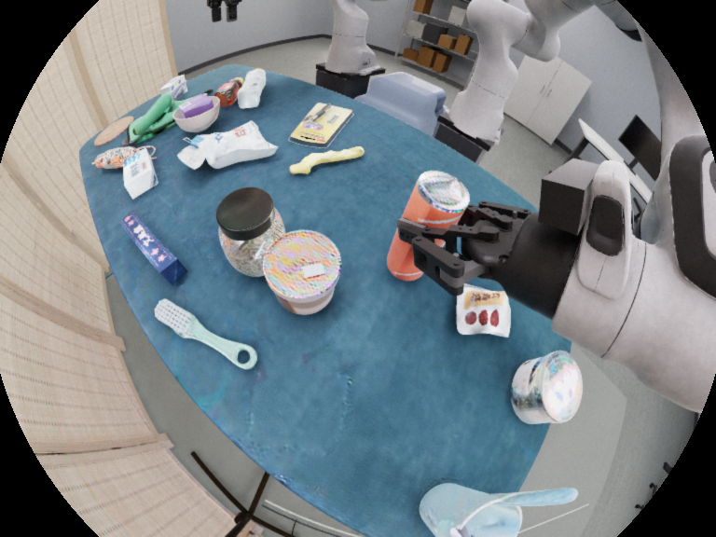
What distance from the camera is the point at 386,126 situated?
0.56m

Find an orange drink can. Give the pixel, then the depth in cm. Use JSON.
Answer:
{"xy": [433, 200], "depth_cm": 21.1}

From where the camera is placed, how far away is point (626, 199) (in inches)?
2.91

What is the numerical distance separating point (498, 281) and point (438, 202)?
0.277 ft

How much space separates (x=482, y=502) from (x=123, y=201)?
0.70m

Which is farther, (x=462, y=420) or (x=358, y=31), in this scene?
(x=358, y=31)

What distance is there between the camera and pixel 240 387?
0.833 ft

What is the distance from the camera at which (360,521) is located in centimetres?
19.3

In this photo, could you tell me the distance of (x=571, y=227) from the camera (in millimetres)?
100

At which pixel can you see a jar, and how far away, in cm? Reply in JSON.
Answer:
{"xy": [247, 251], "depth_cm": 26.0}

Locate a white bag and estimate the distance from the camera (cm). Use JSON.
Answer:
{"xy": [222, 156], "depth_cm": 38.6}

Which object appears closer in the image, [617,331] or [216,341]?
[617,331]

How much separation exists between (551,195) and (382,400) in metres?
0.27

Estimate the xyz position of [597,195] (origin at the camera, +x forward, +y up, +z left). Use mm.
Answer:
(89, 38, -125)

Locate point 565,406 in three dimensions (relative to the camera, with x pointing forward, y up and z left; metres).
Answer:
(0.226, -0.183, -0.274)

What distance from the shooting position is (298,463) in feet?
0.73

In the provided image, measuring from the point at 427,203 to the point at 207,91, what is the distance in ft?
2.66

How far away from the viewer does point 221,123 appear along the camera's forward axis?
0.49 meters

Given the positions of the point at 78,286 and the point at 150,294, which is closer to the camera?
the point at 150,294

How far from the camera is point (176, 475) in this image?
54.4cm
